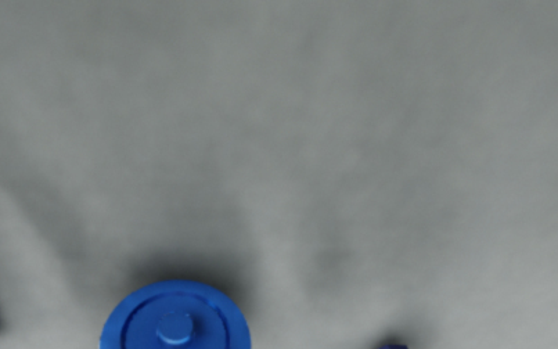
The depth at pixel (432, 345) is 0.123m.
The depth at pixel (189, 168) is 0.077m.
The depth at pixel (475, 279) is 0.110m.
The depth at pixel (413, 112) is 0.081m.
The depth at pixel (344, 132) is 0.080m.
The depth at pixel (104, 166) is 0.072m.
Pixel (298, 100) appears at a camera distance of 0.075m.
